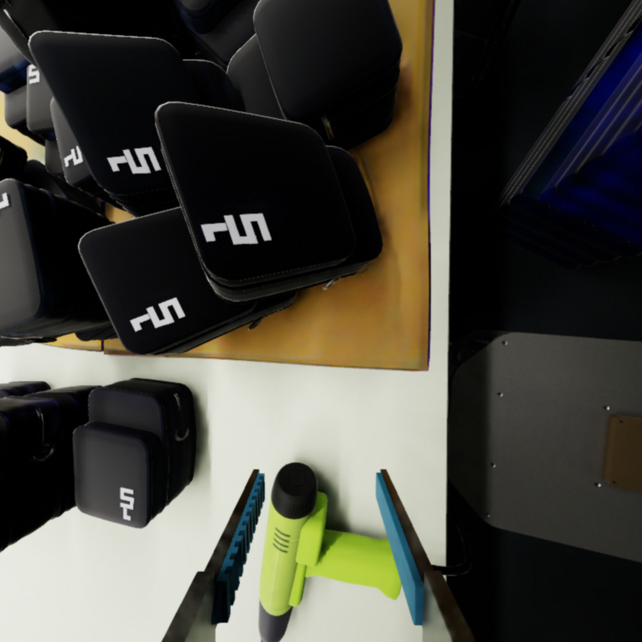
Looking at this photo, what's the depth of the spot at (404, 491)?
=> It's about 253 millimetres away.
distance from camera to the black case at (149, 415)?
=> Depth: 265 millimetres.
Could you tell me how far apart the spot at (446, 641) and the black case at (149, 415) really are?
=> Approximately 342 millimetres.
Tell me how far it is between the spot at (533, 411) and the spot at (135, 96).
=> 915 millimetres or so.
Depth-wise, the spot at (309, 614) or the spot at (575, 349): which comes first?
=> That would be the spot at (309, 614).
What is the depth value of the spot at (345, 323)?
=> Approximately 262 millimetres.
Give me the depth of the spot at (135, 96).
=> It's roughly 180 millimetres from the lens.
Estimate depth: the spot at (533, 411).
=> Roughly 504 millimetres from the viewpoint.
